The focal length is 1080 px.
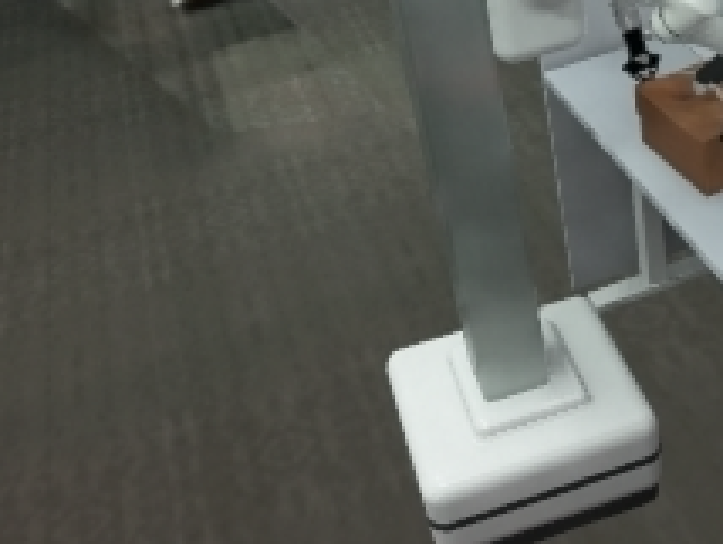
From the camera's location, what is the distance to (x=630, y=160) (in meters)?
2.35

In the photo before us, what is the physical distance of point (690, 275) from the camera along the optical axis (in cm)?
309.7

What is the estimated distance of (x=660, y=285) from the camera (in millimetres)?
3089

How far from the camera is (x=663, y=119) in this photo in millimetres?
2218

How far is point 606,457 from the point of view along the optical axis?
238.7 cm

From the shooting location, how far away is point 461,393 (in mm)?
2539

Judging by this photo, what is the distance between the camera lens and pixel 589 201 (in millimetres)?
3022

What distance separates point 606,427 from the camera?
2374 mm

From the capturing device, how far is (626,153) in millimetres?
2378
